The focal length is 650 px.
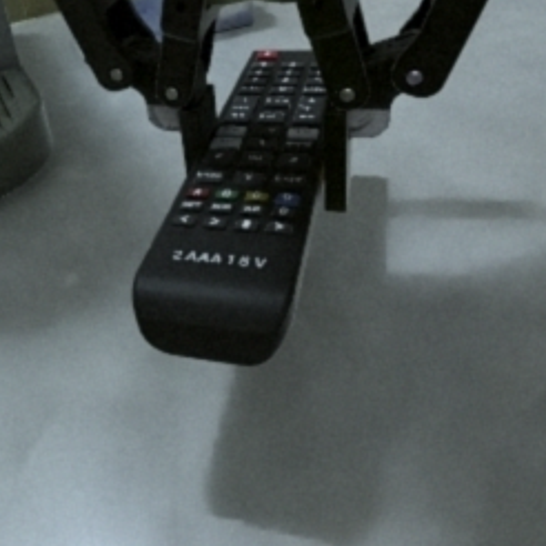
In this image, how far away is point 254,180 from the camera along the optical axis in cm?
19.7

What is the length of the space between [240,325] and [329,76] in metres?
0.079

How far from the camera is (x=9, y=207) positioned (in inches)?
11.91

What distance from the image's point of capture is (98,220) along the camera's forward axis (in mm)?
292

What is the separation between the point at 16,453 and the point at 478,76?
0.317 meters

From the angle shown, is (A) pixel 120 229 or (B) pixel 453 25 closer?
(B) pixel 453 25

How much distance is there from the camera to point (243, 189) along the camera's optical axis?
0.644ft

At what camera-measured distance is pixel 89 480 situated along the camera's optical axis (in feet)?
0.641

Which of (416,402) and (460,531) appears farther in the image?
(416,402)

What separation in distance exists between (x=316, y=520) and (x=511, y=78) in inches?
11.29

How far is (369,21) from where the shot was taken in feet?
1.515

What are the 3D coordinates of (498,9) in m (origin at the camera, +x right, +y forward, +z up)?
(0.153, 0.462, 0.182)

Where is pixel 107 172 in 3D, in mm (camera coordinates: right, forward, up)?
(-85, 324, 52)

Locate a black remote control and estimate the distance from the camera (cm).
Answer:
(243, 300), 16.1 cm

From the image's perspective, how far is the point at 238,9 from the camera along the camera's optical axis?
0.458m

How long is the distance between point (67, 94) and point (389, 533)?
12.66 inches

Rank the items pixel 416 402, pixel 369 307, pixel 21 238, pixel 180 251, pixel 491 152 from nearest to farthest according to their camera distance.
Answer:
pixel 180 251, pixel 416 402, pixel 369 307, pixel 21 238, pixel 491 152

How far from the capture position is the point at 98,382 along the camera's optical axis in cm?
22.2
